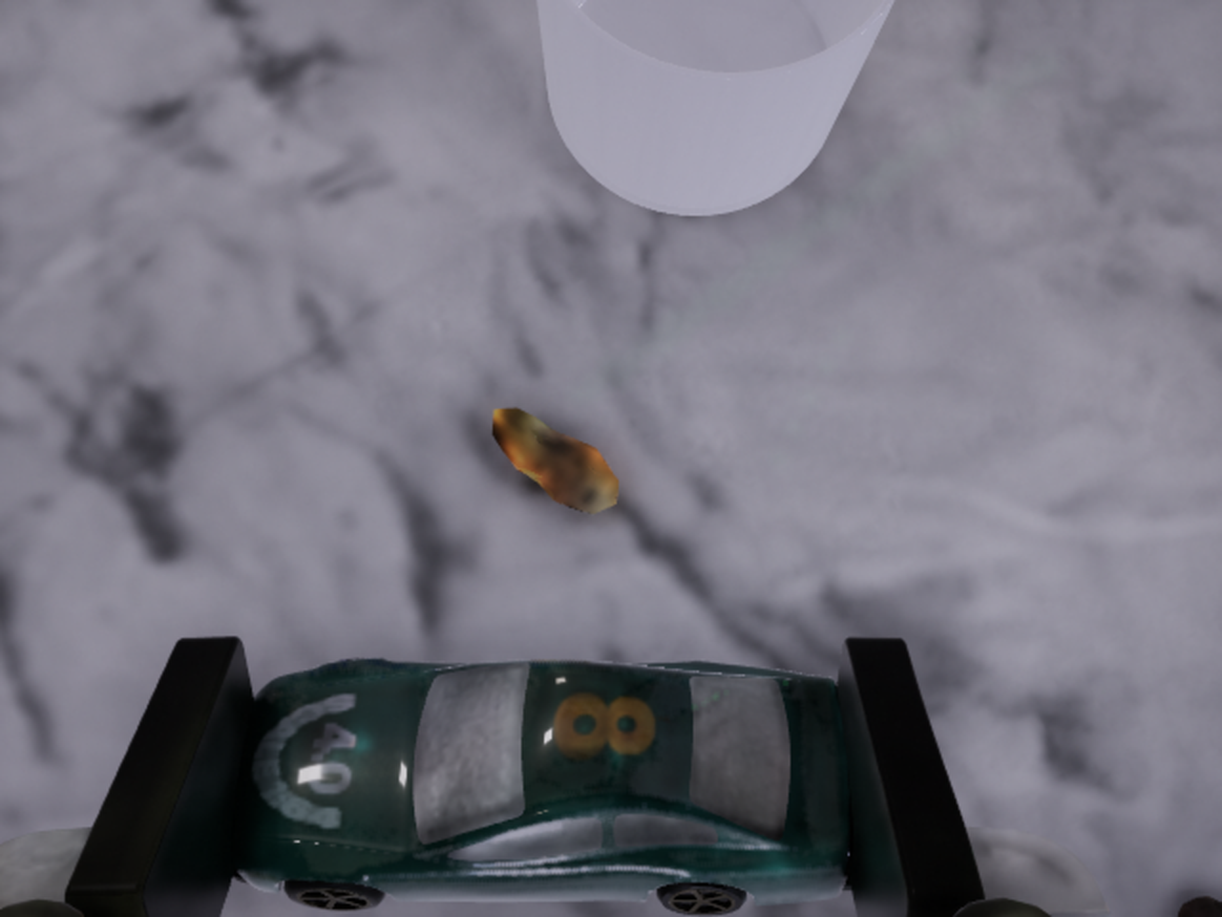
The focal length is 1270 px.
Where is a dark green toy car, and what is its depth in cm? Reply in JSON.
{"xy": [736, 816], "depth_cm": 13.6}
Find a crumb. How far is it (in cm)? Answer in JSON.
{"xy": [566, 465], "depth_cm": 18.8}
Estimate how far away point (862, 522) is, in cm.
19.1
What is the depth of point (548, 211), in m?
0.198
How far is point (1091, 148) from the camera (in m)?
0.200
